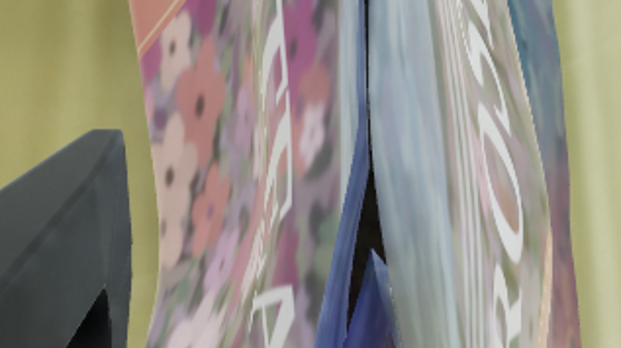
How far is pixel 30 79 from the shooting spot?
298 millimetres

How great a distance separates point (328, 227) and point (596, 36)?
0.147m

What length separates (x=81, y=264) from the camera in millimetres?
105

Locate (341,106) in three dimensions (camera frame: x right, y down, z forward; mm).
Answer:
(3, -7, 157)

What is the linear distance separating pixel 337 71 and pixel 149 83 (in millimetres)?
97

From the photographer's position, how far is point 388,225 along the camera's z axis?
0.128m

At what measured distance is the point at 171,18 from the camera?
247 mm

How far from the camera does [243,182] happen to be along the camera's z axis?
0.708ft

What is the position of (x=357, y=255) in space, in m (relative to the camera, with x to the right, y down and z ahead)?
(0.006, 0.011, 0.209)

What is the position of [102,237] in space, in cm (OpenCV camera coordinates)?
(-1.5, 0.5, 11.3)

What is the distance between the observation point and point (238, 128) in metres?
0.220

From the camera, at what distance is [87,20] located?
0.994 feet

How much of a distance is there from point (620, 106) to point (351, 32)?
0.144 m

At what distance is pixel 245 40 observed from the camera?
0.216 meters

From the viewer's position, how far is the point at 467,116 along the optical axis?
0.553 ft
